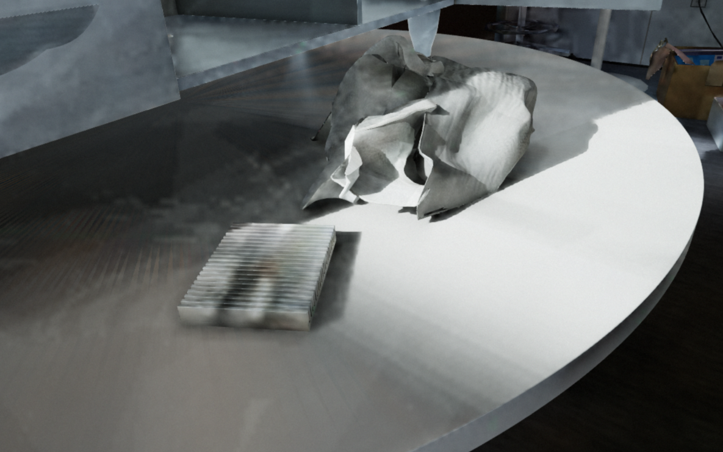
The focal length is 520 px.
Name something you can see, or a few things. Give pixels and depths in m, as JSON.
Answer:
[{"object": "crumpled cloth", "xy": [436, 111], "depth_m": 0.339}]

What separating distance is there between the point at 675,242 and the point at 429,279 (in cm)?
14.3

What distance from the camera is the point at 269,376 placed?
0.701 feet

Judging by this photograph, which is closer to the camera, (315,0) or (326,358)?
(326,358)

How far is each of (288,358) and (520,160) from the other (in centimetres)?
25.7

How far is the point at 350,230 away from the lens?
1.034 ft

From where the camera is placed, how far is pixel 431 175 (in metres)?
0.31

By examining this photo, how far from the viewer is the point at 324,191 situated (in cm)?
33.3

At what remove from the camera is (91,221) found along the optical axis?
336 millimetres

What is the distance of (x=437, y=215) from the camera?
32.8 cm

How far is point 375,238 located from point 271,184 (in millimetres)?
109

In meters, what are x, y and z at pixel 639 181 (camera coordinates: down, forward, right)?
(-0.031, 0.361, 0.192)

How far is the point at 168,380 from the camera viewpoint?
0.21 metres

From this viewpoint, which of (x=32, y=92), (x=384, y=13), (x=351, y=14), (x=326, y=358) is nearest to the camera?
(x=326, y=358)

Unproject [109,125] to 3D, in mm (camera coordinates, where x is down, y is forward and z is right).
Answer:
(-100, 510, -249)

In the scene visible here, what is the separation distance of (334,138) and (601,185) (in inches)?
7.31

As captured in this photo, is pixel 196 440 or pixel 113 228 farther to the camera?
pixel 113 228

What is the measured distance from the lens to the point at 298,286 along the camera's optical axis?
9.77 inches
